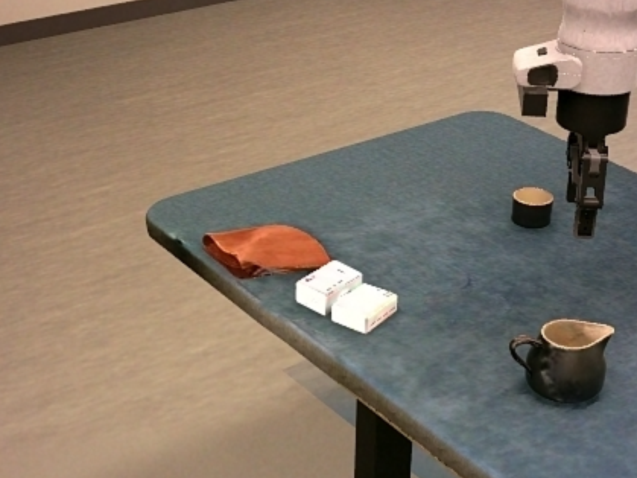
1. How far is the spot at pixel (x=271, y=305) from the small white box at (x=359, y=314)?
around 0.13 meters
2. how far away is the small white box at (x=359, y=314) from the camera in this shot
around 1.48 meters
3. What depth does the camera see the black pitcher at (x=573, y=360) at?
around 1.33 meters
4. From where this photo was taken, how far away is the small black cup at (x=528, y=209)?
around 1.72 meters
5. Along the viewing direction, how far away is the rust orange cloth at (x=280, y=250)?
around 1.63 meters
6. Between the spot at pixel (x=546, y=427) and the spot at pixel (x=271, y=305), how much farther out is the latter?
around 0.22 meters
